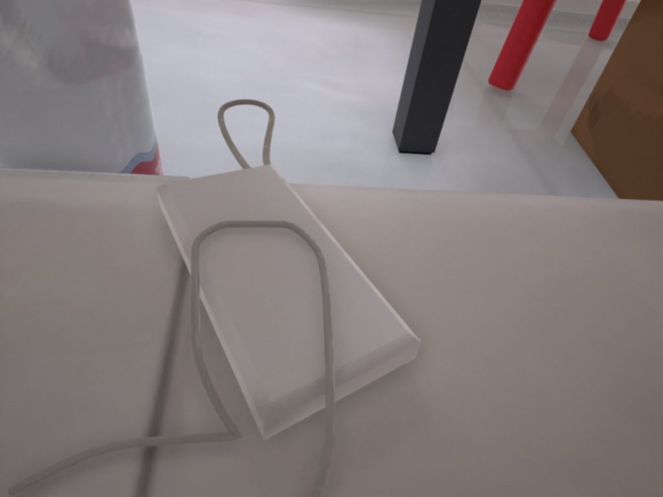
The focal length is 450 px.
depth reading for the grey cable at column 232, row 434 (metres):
0.150
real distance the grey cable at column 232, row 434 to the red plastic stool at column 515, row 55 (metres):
0.692
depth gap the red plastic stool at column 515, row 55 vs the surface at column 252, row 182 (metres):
0.442
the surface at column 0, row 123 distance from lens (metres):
0.239
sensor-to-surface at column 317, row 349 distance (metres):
0.156
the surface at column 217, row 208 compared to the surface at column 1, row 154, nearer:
surface at column 217, row 208
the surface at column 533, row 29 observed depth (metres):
0.643
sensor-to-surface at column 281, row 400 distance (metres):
0.141
